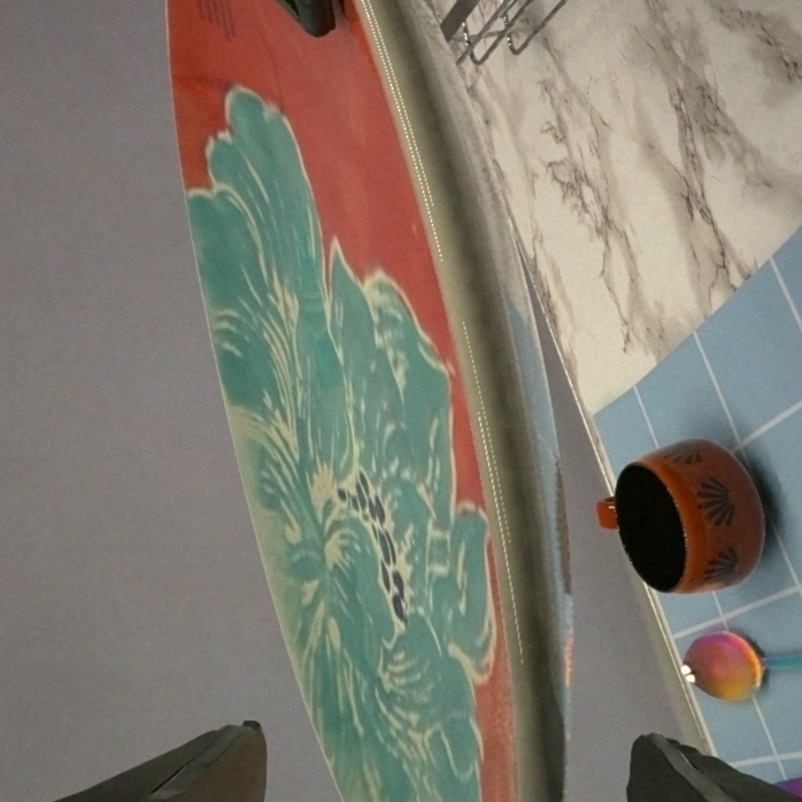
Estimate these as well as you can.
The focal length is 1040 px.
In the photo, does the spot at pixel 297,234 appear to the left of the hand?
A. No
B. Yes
B
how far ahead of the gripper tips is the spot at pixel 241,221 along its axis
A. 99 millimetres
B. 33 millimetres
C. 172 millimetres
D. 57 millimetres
C
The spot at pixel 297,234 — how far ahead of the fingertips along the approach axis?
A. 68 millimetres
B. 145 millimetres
B
